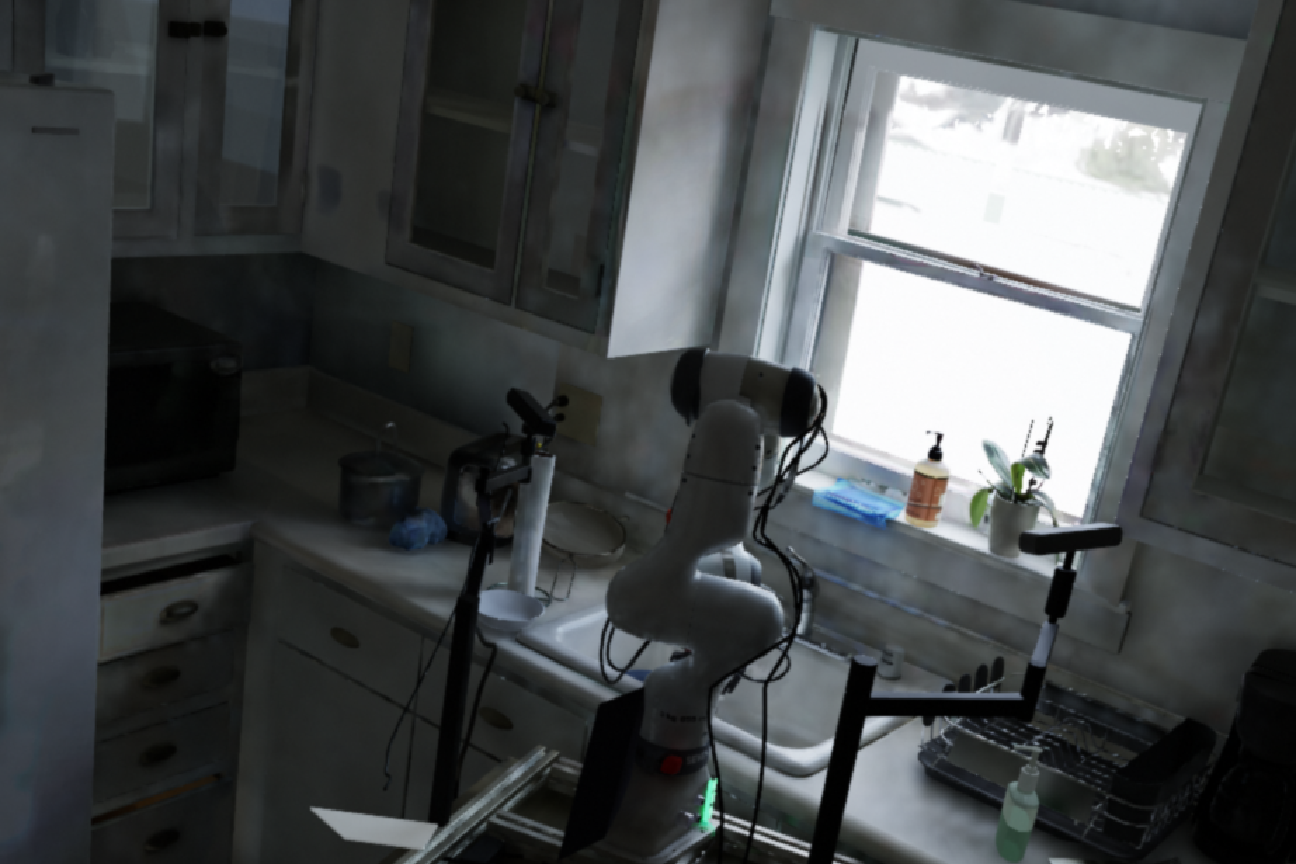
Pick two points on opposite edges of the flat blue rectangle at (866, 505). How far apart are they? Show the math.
True size ~ 17.3 cm
Endpoints: (817, 488), (898, 516)
Size in the image = sqrt((898 - 817)**2 + (516 - 488)**2) = 86 px
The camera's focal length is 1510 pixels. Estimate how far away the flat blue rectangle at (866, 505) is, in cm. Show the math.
Distance from the camera = focal length * true size / size in the image = 1510 * 17.3 / 86 = 303.8 cm
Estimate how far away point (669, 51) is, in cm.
265.0
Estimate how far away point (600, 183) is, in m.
2.737
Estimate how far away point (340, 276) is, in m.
3.661
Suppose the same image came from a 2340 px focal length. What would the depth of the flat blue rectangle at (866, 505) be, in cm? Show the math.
Distance from the camera = focal length * true size / size in the image = 2340 * 17.3 / 86 = 470.7 cm
